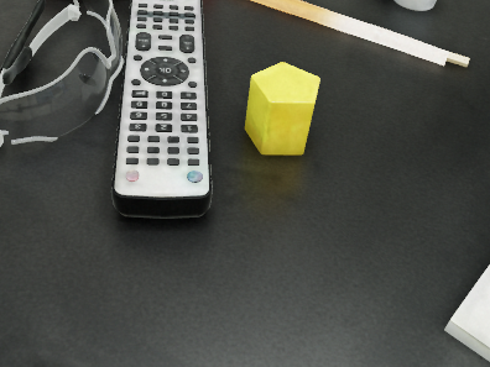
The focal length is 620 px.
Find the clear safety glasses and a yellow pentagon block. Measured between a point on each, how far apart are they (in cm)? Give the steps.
Clear safety glasses: pixel (88, 84), depth: about 35.1 cm
Yellow pentagon block: pixel (272, 95), depth: about 34.1 cm
Gap in the image plane: about 10.5 cm
Depth gap = 35.1 - 34.1 = 1.0 cm
Total distance = sqrt(gap in the image plane^2 + depth gap^2) = sqrt(10.5^2 + 1.0^2) = 10.5 cm
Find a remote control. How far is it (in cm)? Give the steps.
Position in the image: (172, 56)
Edge pixels: (120, 103), (207, 103)
Apparent size = 207 - 120 = 87 px
True size: about 4.9 cm
Depth = focal length * true size / apparent size = 620 * 4.9 / 87 = 34.9 cm
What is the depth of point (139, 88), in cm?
35.9
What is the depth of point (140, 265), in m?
0.30
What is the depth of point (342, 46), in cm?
46.0
